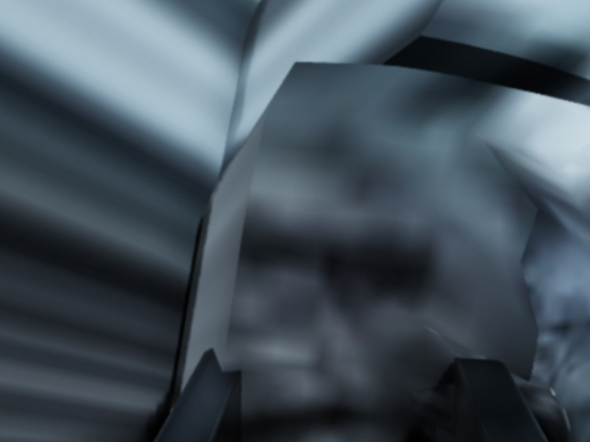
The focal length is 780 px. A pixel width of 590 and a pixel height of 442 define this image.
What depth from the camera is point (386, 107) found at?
0.096m

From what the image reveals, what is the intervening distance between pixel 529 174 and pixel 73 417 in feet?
0.290

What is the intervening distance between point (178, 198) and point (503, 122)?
7.9cm

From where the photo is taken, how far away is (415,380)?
0.333ft

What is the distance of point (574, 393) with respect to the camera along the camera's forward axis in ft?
0.334

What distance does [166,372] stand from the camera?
15.8cm

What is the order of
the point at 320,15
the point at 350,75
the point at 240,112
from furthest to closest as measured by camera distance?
the point at 240,112 > the point at 320,15 > the point at 350,75

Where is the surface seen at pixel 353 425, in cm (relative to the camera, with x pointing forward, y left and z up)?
(9.9, -0.7, -2.6)

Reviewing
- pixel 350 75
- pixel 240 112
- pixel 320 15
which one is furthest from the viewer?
pixel 240 112

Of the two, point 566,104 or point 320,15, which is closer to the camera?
point 566,104

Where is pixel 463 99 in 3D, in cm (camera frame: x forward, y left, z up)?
(9.6, -2.1, 1.5)

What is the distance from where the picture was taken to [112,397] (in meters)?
0.144

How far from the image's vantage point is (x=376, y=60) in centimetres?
11.0

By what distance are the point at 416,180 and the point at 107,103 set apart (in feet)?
0.248

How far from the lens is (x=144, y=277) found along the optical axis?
0.149m

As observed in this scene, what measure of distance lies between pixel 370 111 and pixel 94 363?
7.4cm

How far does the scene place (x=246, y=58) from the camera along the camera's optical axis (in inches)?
6.67

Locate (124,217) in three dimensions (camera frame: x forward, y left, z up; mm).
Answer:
(144, 31, 1)

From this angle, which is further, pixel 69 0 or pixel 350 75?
pixel 69 0

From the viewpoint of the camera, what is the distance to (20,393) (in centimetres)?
12.9

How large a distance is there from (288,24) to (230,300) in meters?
0.070

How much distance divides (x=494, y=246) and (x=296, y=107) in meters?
0.031
